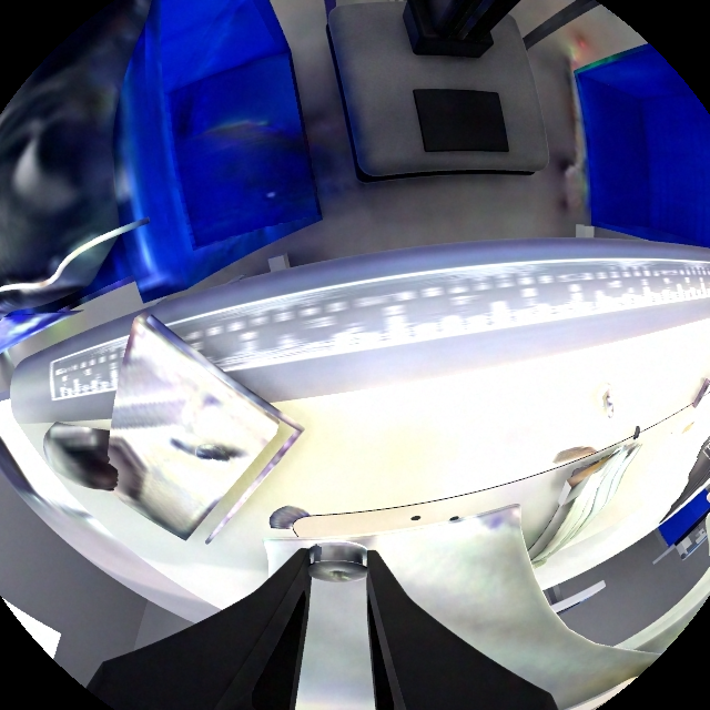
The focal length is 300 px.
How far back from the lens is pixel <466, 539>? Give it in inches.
around 5.5 in
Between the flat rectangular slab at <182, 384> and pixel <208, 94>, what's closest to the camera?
the flat rectangular slab at <182, 384>
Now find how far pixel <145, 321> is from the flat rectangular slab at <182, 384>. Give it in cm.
around 2.6 cm
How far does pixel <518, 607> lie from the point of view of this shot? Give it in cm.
around 9.5 cm
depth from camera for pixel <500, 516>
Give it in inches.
around 5.7 in
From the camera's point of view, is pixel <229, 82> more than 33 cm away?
yes
